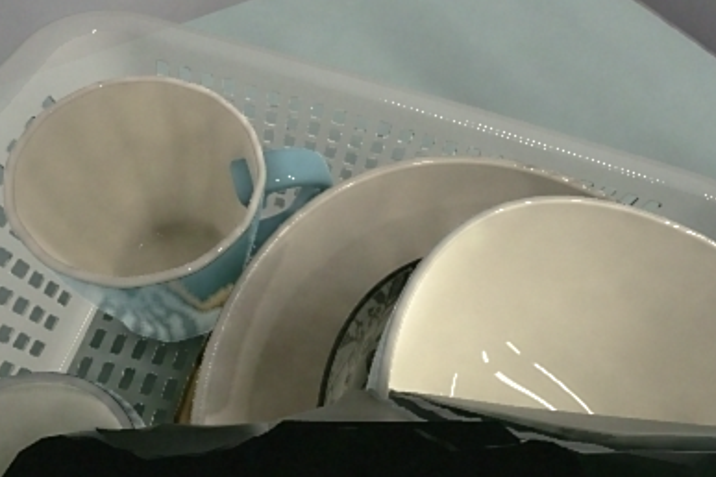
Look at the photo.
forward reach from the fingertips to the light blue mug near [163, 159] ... 5.3 inches
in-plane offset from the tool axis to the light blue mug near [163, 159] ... Left: 3.3 inches, then up: 0.3 inches
